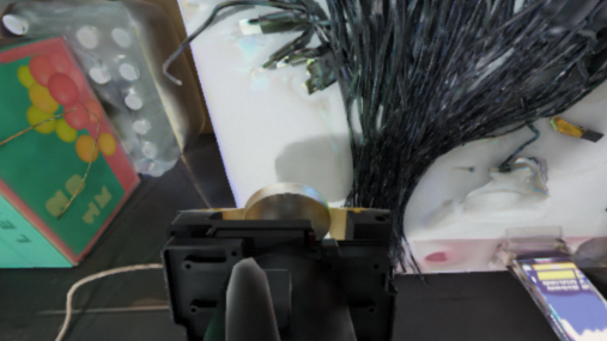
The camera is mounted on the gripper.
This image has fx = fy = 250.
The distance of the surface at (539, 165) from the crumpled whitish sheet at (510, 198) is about 1.9 in.
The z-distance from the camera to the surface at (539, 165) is 10.6 in.
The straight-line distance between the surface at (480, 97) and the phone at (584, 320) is 11.3 in.
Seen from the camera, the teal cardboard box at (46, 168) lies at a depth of 15.0 in.
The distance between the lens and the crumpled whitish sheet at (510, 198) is 10.2 in.
